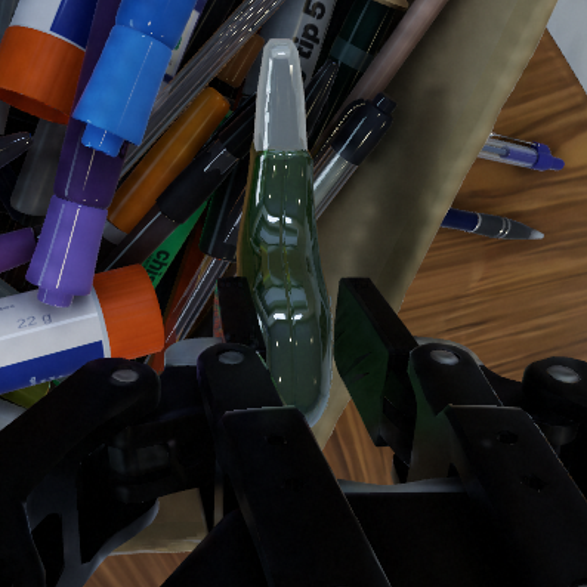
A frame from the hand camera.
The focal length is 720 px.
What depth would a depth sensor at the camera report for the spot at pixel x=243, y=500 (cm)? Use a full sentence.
Along the camera's viewing axis, the spot at pixel x=243, y=500 is 8.8 centimetres out.
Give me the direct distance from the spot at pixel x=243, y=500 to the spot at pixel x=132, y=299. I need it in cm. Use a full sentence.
The vector from the spot at pixel x=243, y=500 to the spot at pixel x=132, y=299 has a length of 11.6 centimetres.
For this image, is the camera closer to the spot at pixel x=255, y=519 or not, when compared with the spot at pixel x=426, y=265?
yes
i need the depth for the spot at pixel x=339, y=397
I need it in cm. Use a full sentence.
Along the camera's viewing axis, the spot at pixel x=339, y=397 is 21.7 centimetres out.
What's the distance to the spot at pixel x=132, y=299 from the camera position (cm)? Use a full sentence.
Measured from the camera, the spot at pixel x=132, y=299 is 19.5 centimetres away.
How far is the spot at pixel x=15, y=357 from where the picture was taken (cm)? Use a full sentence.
The estimated depth of the spot at pixel x=15, y=357 from the camera is 18.3 centimetres.
